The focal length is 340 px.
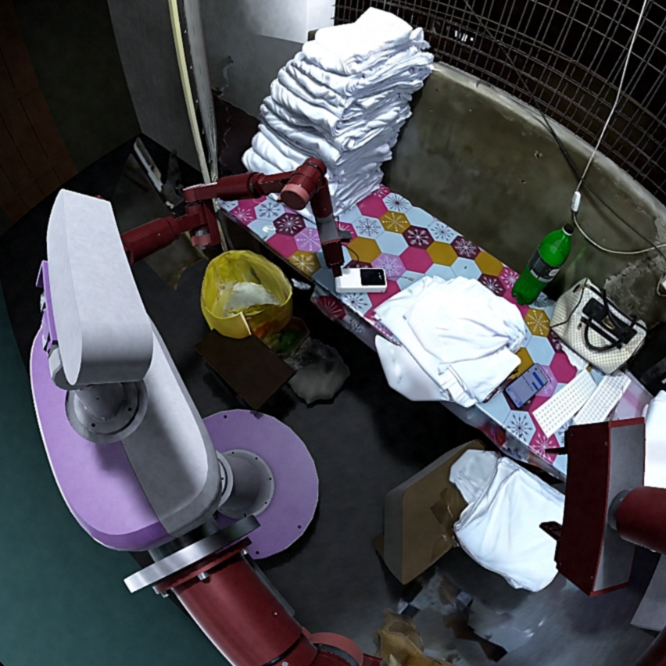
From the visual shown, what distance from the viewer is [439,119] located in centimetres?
85.5

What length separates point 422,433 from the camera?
59.47 inches

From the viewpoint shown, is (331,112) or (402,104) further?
(402,104)

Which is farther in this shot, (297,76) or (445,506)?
(445,506)

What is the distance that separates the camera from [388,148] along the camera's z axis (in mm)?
967

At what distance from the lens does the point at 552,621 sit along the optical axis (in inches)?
40.54

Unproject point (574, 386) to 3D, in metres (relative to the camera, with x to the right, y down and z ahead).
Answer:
(0.721, 0.175, 0.843)

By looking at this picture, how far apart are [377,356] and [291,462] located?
72.7cm

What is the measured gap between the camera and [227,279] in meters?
1.515

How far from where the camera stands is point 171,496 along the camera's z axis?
0.254 m

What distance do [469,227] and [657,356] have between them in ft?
2.594

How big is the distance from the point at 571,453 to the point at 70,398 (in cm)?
50.8

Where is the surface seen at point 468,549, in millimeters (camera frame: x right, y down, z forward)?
(368, 612, 773)

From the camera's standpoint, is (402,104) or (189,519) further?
(402,104)

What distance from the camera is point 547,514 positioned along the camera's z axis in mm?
790

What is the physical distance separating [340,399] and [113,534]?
4.535ft

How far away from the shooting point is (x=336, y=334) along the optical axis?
172.3 cm
